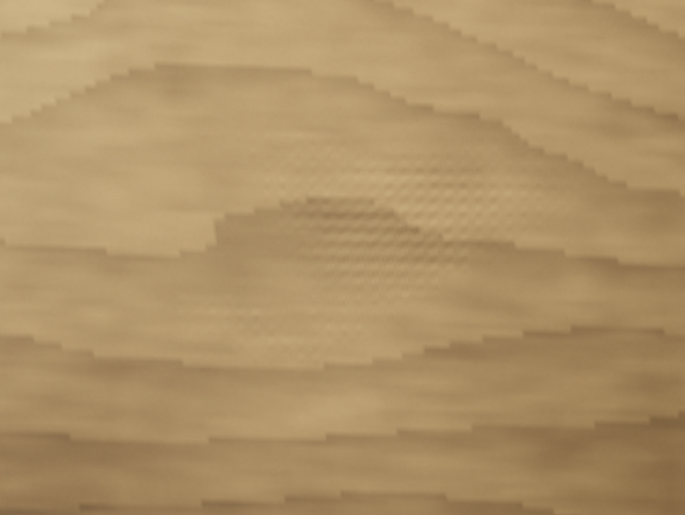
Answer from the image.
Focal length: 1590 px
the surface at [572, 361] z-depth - 10.5 centimeters.
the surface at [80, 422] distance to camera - 10.4 centimeters.
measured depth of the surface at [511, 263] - 10.4 centimeters.
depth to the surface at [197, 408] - 10.4 centimeters.
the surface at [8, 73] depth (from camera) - 10.2 centimeters.
